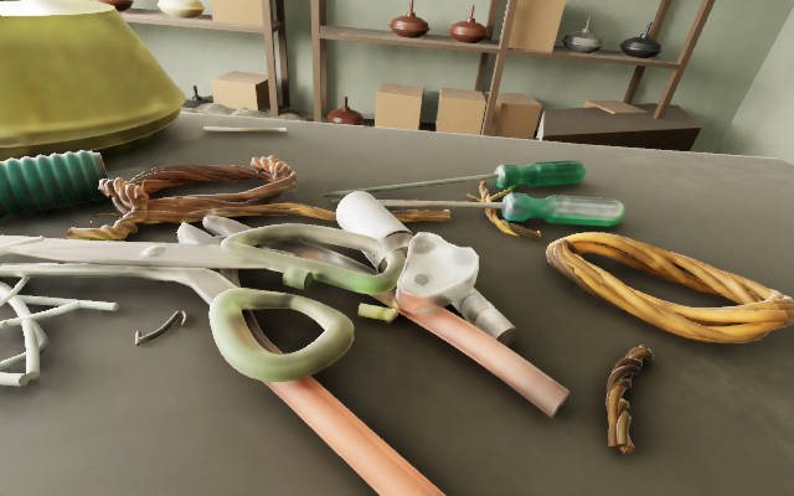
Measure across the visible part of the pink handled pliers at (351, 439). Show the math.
Actual size: about 1.2 cm
Opposite edges: (339, 454), (365, 425)
Size in the image = sqrt((365 - 339)^2 + (454 - 425)^2) = 39 px
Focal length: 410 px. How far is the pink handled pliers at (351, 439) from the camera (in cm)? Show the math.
Depth = focal length * actual size / size in the image = 410 * 1.2 / 39 = 12.6 cm
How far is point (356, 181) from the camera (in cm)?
32.5
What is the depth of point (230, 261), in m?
0.196
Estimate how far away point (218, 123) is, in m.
0.412
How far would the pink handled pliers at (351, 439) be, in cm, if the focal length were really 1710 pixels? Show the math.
Depth = focal length * actual size / size in the image = 1710 * 1.2 / 39 = 52.6 cm
